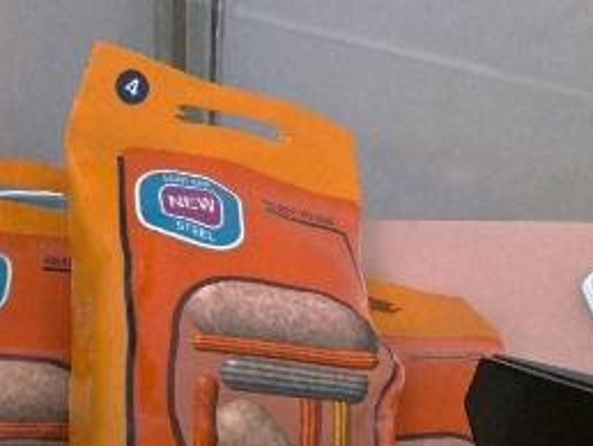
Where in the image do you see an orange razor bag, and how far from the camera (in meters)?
(235, 355), 0.140 meters

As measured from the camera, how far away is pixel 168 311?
14.0 centimetres

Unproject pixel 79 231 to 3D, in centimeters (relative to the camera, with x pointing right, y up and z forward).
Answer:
(-4.3, -0.2, 15.2)

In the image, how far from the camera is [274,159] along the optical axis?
7.60 inches

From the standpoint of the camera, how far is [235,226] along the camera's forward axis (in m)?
0.164

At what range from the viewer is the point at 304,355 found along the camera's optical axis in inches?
5.87

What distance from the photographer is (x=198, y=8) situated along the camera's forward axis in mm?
386

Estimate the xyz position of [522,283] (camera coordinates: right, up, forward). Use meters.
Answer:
(0.065, -0.018, 0.242)

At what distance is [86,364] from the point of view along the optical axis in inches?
5.37

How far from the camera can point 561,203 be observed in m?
0.408

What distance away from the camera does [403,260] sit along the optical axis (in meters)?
0.244
